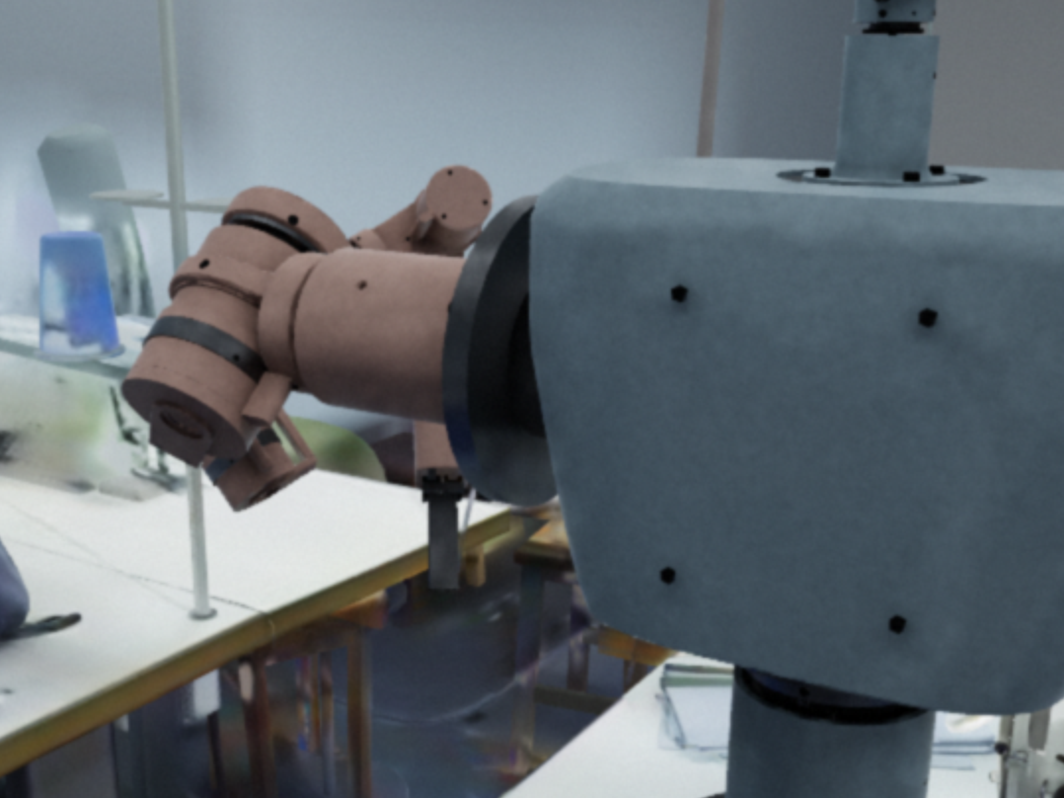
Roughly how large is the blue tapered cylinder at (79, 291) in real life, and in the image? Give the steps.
Actual size ≈ 13.9 cm
Opposite edges: (79, 231), (79, 355)
Size in the image = 355 − 231 = 124 px
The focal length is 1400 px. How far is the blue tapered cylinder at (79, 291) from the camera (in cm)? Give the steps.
Distance = focal length × actual size ÷ size in the image = 1400 × 13.9 ÷ 124 = 156.9 cm
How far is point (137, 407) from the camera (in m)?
0.85
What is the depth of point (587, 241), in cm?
62.0
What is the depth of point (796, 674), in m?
0.62
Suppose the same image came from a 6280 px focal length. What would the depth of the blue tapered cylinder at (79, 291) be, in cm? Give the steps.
Distance = focal length × actual size ÷ size in the image = 6280 × 13.9 ÷ 124 = 704.0 cm
